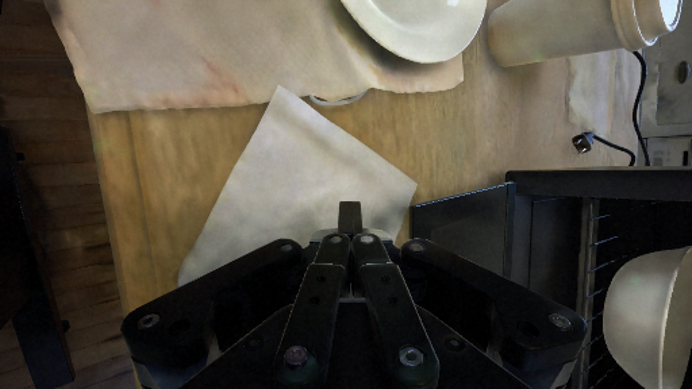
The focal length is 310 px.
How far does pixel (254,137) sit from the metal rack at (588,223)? 0.278 m.
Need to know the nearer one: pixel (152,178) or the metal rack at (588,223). Pixel (152,178).
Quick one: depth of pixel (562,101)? 0.405 m.
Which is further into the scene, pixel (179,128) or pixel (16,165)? Pixel (16,165).
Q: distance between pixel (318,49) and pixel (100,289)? 1.023 m.
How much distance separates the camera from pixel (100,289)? 0.883 m.
